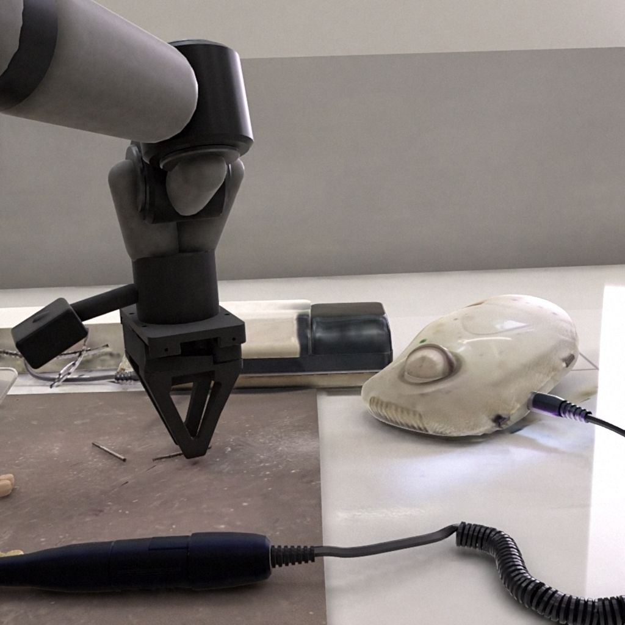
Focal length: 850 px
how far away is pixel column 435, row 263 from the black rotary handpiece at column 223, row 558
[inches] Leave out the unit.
32.7
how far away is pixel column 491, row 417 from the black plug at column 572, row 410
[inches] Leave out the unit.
2.3
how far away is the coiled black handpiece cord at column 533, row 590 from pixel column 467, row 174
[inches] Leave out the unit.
32.9
